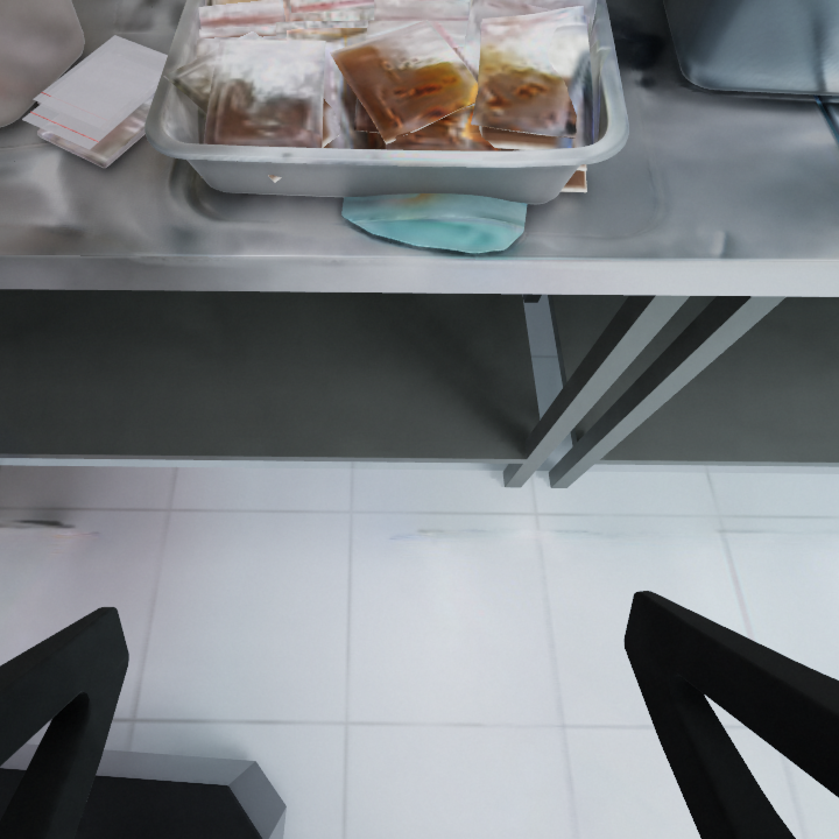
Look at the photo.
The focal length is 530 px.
1. The filled sauce sachet at (526, 101): lateral and vertical shift needed to align the TCP?
Approximately 10.7 cm to the right and 13.5 cm up.
2. The spot at (578, 230): lateral and vertical shift needed to align the TCP?
Approximately 15.8 cm to the right and 5.6 cm up.
3. The tray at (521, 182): lateral and vertical shift needed to align the TCP?
Approximately 11.0 cm to the right and 8.8 cm up.
4. The light teal cloth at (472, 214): lateral and vertical shift needed to align the TCP?
Approximately 7.9 cm to the right and 6.7 cm up.
5. The spot at (301, 97): lateral and vertical shift needed to align the TCP?
Approximately 4.0 cm to the left and 14.1 cm up.
6. The spot at (230, 281): lateral and vertical shift needed to align the TCP?
Approximately 9.8 cm to the left and 2.0 cm up.
7. Forward distance along the gripper's axis, fingertips to the light teal cloth?
It's 31.8 cm.
8. how far ahead of the gripper tips is the tray along its axis
I'd say 31.5 cm.
